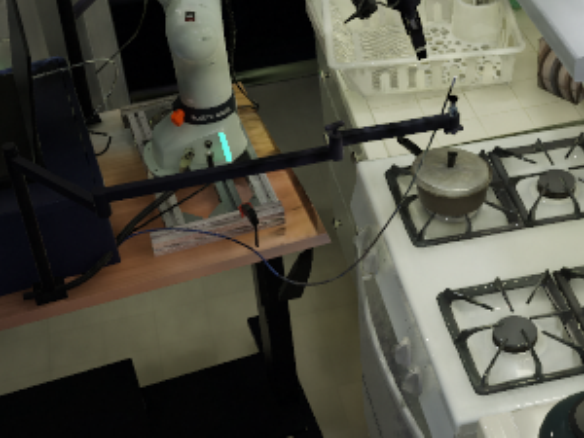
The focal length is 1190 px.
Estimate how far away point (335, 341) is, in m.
3.396
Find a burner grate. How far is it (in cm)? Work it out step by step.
Pixel: (495, 388)
Edge pixels: (453, 345), (573, 318)
Apparent span = sqrt((573 - 453)^2 + (345 - 318)^2) = 123 px
Real span: about 22.8 cm
Depth = focal length * real span / apparent span = 1190 * 22.8 / 123 = 220.6 cm
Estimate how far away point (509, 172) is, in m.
2.566
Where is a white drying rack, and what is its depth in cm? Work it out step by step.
Pixel: (477, 26)
Edge pixels: (325, 48), (519, 29)
Apparent span = sqrt((519 - 325)^2 + (48 - 29)^2) = 195 px
Real span: about 45.1 cm
Depth = focal length * real span / apparent span = 1190 * 45.1 / 195 = 275.2 cm
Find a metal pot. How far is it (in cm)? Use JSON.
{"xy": [472, 205], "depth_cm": 234.6}
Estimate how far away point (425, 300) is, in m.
2.202
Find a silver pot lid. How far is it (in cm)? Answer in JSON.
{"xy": [446, 168], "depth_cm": 236.2}
